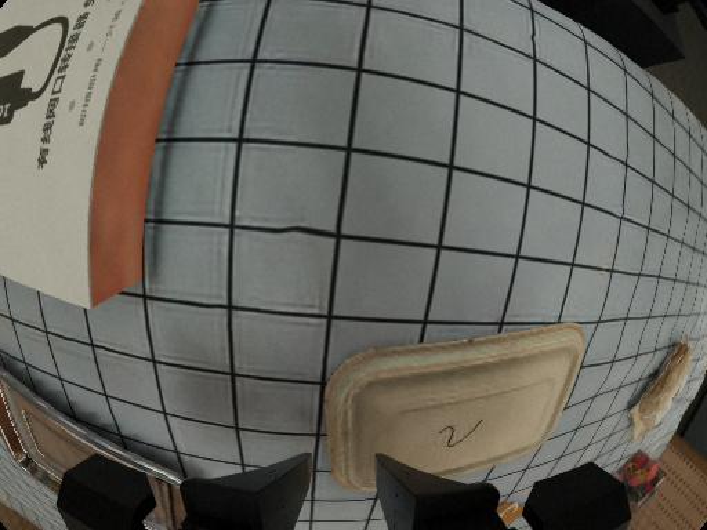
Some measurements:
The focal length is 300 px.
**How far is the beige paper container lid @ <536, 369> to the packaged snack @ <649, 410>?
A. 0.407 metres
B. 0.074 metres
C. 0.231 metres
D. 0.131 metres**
C.

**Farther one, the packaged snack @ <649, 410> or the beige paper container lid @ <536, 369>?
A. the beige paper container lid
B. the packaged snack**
B.

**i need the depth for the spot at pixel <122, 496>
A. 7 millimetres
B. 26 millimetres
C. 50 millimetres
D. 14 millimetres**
C.

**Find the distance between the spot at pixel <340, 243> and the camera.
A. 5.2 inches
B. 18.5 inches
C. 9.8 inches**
A.

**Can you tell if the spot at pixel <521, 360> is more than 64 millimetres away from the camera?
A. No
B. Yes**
B.

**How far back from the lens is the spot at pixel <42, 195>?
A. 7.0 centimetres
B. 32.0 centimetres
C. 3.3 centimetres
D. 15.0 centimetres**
A.

